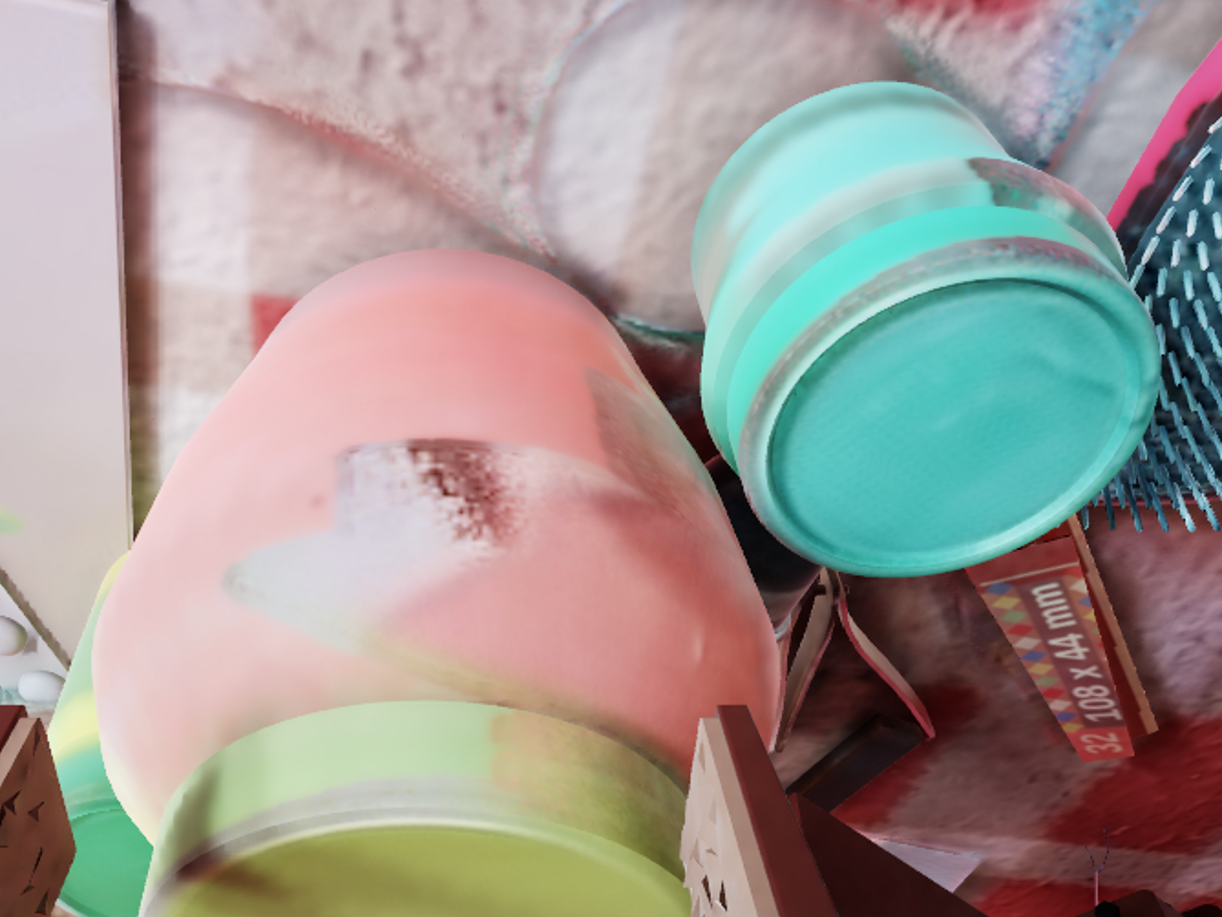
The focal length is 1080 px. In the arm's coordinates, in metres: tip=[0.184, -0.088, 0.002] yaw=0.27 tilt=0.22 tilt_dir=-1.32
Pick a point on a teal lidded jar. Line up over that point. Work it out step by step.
Teal lidded jar: pixel (905, 141)
Where the gripper would land: (381, 703)
Offset right in the image ≈ 0.081 m
Offset up in the image ≈ 0.037 m
Image right, in the arm's axes = (cos(yaw), sin(yaw)) = (cos(0.27), sin(0.27)) = (0.964, 0.267)
Image up, in the arm's axes = (-sin(yaw), cos(yaw)) = (-0.267, 0.964)
Move = offset right × image right + offset up × image up = 0.081 × (0.964, 0.267) + 0.037 × (-0.267, 0.964) = (0.068, 0.057) m
Target = tip + move = (0.184, -0.088) + (0.068, 0.057) = (0.252, -0.031) m
Distance to move = √(0.068² + 0.057²) = 0.089 m
Lined up before moving (within 0.02 m)? 0.089 ≥ 0.02, so no
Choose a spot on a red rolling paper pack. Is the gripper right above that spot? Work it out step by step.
Red rolling paper pack: pixel (1063, 658)
Where the gripper would land: (381, 703)
Offset right in the image ≈ 0.175 m
Offset up in the image ≈ -0.117 m (as if seen from straight overhead; perspective puts the point's pixel above the landing spot)
Image right, in the arm's axes = (cos(yaw), sin(yaw)) = (cos(0.27), sin(0.27)) = (0.964, 0.267)
Image up, in the arm's axes = (-sin(yaw), cos(yaw)) = (-0.267, 0.964)
Move = offset right × image right + offset up × image up = 0.175 × (0.964, 0.267) + (-0.117) × (-0.267, 0.964) = (0.200, -0.066) m
Target = tip + move = (0.184, -0.088) + (0.200, -0.066) = (0.384, -0.154) m
Distance to move = √(0.200² + (-0.066)²) = 0.211 m
Lined up (within 0.02 m)? 0.211 ≥ 0.02, so no
